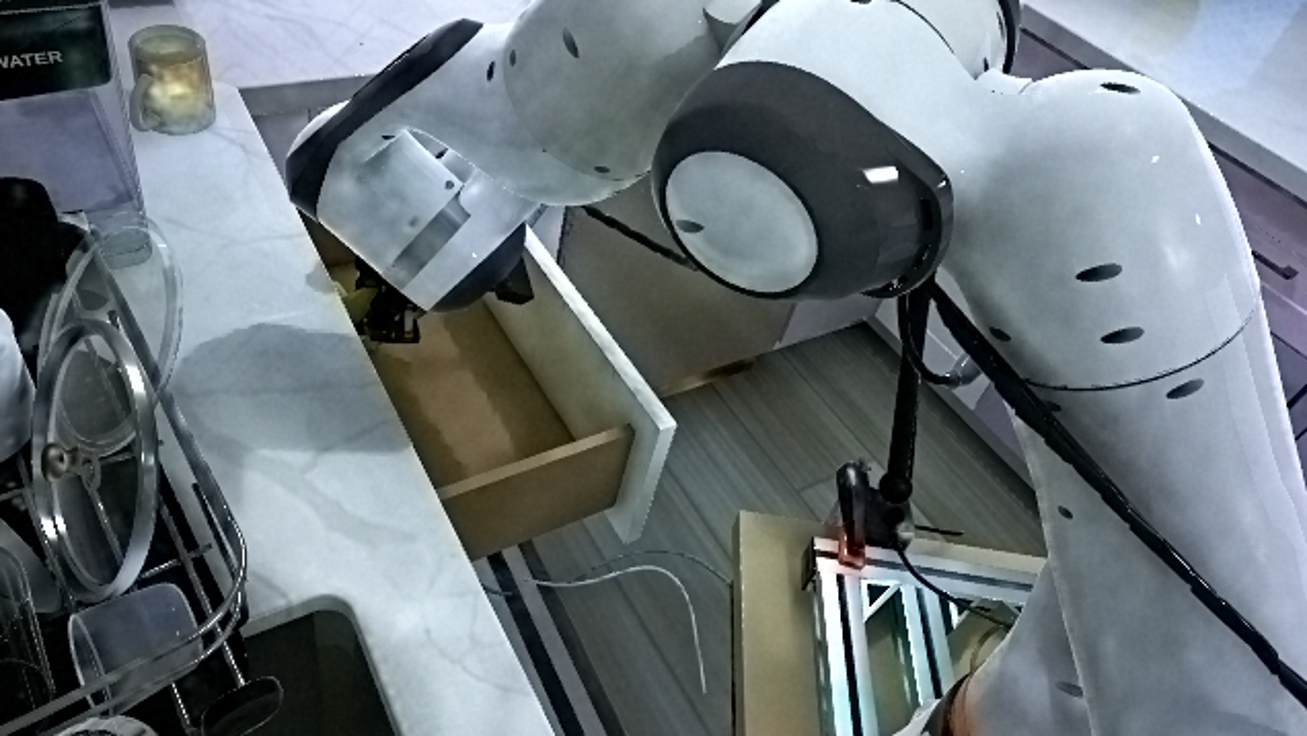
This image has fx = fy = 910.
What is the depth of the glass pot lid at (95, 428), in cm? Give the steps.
True size ≈ 15.9 cm
Edges: (95, 319), (95, 602)
Size in pixels = 602 − 319 = 283 px
Depth = focal length × true size / size in pixels = 910 × 15.9 / 283 = 51.1 cm
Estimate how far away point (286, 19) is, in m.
1.155
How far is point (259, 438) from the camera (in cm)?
68.3
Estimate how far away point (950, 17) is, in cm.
37.7
